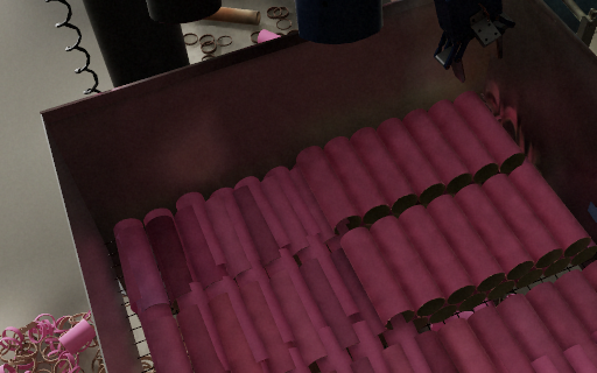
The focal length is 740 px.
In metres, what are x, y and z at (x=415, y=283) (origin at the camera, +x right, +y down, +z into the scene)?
(0.184, 0.153, 1.162)

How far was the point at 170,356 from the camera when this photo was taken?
3.793 feet

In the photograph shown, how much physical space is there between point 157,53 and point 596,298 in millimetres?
863

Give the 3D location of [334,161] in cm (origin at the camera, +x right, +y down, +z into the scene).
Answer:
(6.4, -4.5, 133.3)

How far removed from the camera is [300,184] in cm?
134.7

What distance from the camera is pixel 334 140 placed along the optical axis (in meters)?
1.347

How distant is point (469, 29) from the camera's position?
1041 mm

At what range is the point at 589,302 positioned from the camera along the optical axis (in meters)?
1.173

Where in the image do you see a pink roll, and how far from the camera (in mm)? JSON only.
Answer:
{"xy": [526, 278], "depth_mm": 1261}

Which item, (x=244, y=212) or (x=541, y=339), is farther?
(x=244, y=212)

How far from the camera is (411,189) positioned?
1.278 metres

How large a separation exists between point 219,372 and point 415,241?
380 mm

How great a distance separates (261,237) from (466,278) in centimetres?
35.4

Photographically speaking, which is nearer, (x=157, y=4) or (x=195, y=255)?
(x=157, y=4)

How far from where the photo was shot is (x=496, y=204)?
1262mm

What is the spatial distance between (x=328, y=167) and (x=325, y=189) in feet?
0.167

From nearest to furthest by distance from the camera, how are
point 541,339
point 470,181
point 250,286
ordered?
point 541,339
point 250,286
point 470,181

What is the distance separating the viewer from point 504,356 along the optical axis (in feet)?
3.707
